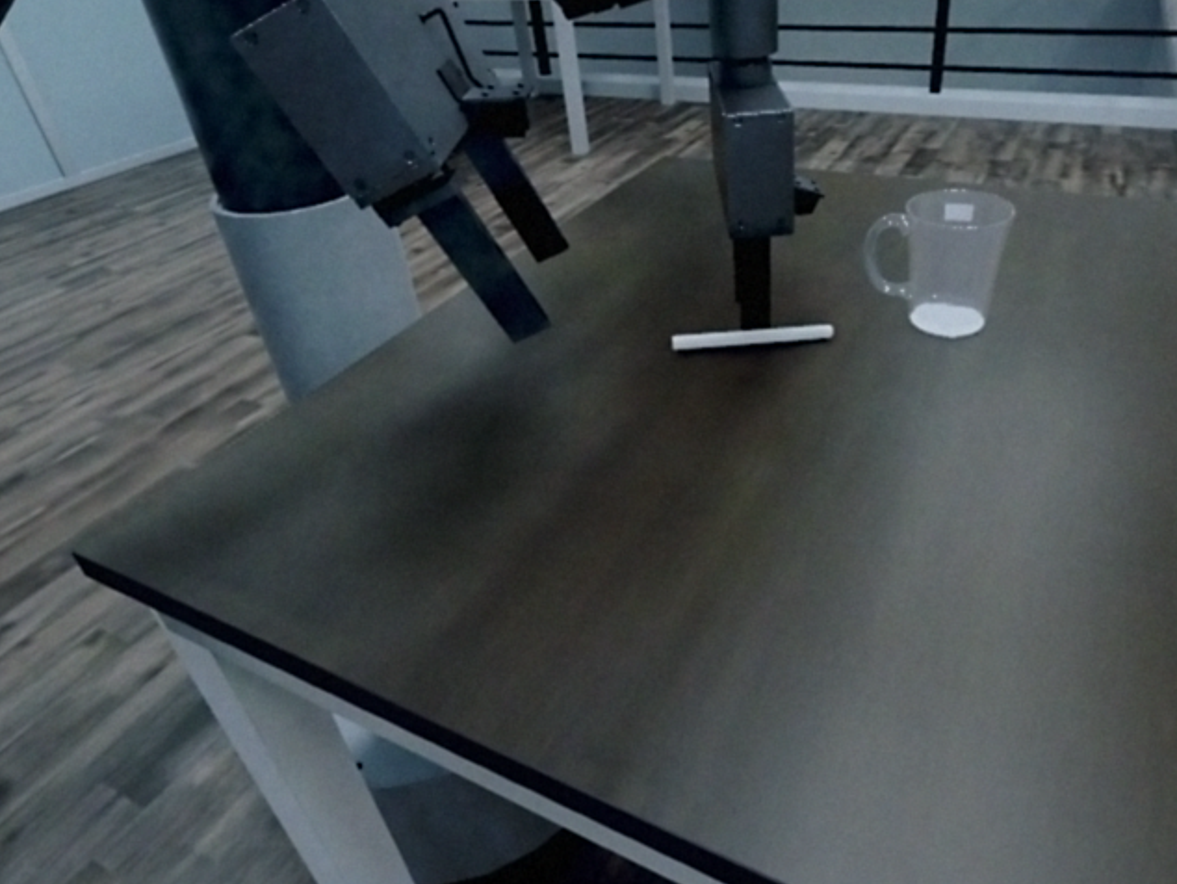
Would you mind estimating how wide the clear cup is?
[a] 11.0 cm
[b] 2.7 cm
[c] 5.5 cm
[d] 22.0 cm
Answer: a
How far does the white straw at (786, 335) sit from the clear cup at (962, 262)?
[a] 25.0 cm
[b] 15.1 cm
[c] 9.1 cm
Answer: b
